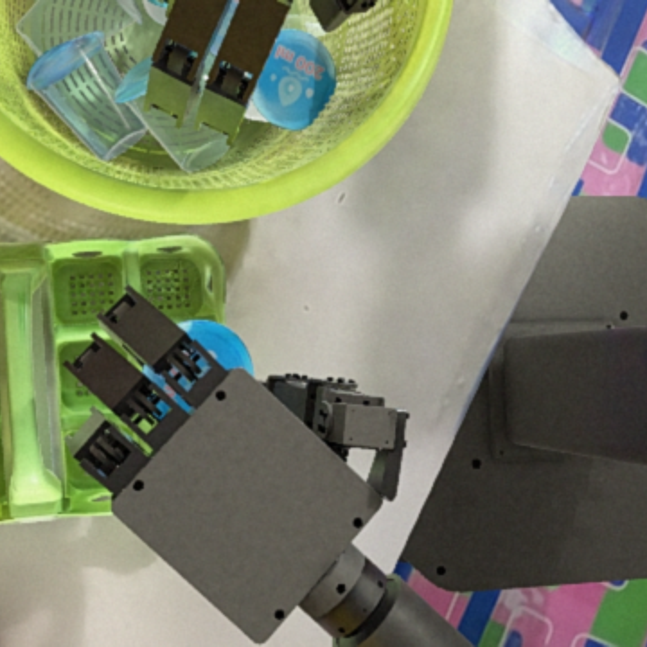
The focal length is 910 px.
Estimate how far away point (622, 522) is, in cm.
120.5
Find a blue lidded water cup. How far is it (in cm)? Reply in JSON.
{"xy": [72, 90], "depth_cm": 65.9}
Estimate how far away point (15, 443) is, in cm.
57.4
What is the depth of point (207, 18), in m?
0.46
